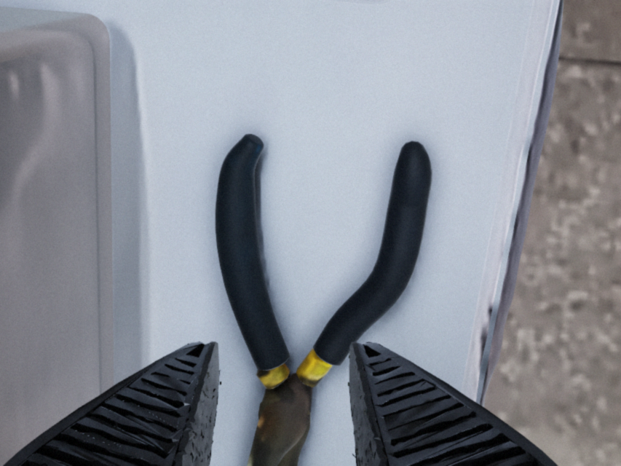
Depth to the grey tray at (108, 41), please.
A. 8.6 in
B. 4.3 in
A.
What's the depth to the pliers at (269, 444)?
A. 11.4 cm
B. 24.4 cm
B.
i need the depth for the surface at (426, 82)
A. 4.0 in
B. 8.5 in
B.
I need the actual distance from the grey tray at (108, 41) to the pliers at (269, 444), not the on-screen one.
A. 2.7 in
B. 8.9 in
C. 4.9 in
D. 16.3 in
C.
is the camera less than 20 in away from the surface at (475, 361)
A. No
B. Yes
B.
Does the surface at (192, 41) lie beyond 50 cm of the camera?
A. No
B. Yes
A.
